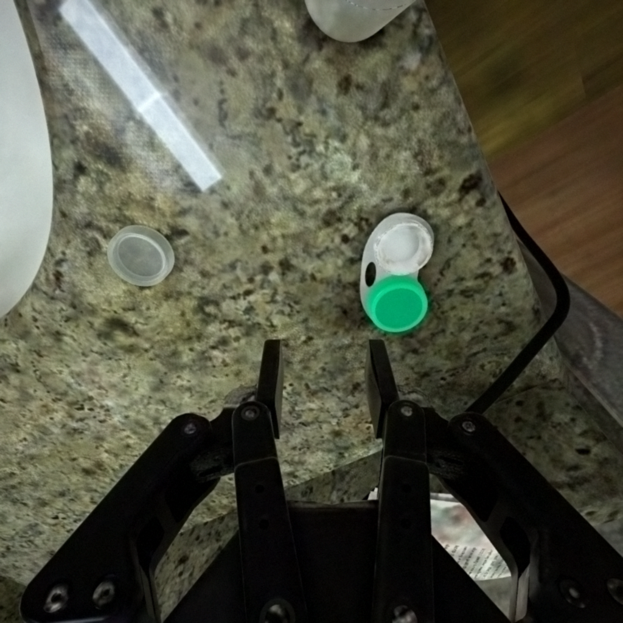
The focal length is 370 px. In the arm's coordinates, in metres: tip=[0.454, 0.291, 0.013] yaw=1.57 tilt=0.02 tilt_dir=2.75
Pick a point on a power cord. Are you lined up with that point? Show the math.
Power cord: pixel (558, 281)
Where the gripper would land: (320, 298)
Offset right in the picture: about 0.146 m
Offset up in the picture: about -0.001 m
Picture right, in the arm's axes = (cos(yaw), sin(yaw)) = (cos(1.57), sin(1.57)) = (0.001, 1.000)
Picture up, in the arm's axes = (-sin(yaw), cos(yaw)) = (-1.000, 0.001)
Move = offset right * picture right + offset up * picture up = 0.146 * (0.001, 1.000) + (-0.001) * (-1.000, 0.001) = (0.001, 0.146) m
New position = tip + move = (0.454, 0.291) + (0.001, 0.146) = (0.455, 0.437) m
Length of the move = sqrt(0.001^2 + 0.146^2) = 0.146 m
Lined up (within 0.02 m)? 0.146 >= 0.02, so no
